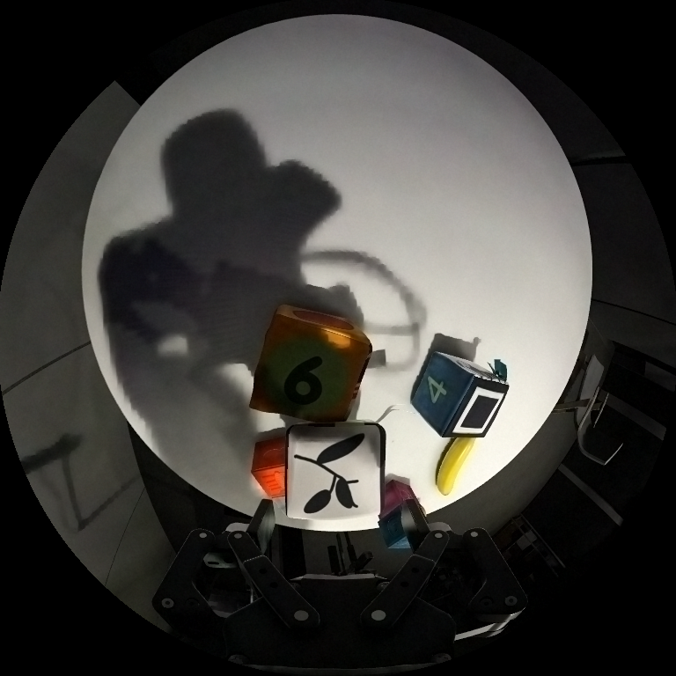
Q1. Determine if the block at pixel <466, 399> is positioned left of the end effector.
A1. No

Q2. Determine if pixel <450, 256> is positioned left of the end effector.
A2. No

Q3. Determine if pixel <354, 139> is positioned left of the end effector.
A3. No

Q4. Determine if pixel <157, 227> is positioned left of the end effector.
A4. Yes

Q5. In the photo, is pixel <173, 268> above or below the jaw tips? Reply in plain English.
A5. In the photo, pixel <173, 268> is above the jaw tips.

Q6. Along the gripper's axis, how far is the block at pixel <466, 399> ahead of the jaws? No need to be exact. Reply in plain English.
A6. The fingertips would come level with the block at pixel <466, 399> after a forward move of 7 cm.

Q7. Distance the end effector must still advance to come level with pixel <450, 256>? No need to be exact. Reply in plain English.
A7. Looking down the gripper's axis, the fingertips are behind pixel <450, 256> by 10 cm.

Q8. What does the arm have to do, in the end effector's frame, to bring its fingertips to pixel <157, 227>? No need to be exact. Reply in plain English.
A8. In the gripper's own frame, the offset from the fingertips to pixel <157, 227> is 19 cm to the left, 23 cm up and 3 cm forward.

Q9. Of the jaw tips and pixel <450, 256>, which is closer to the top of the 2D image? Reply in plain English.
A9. Pixel <450, 256> is closer to the top edge than the jaw tips.

